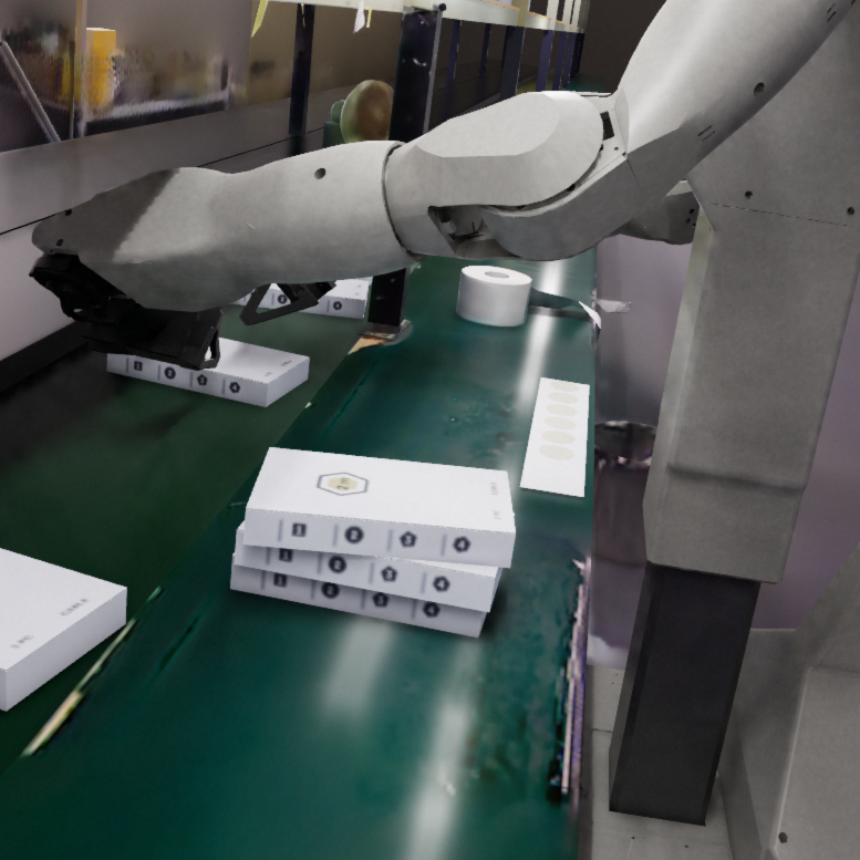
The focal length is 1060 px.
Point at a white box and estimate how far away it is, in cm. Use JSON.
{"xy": [445, 503], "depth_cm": 79.9}
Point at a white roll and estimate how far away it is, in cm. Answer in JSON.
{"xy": [489, 296], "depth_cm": 157.4}
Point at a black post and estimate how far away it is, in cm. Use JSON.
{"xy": [411, 83], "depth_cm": 136.8}
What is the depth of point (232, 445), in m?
1.05
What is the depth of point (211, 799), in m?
0.59
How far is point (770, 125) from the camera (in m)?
1.06
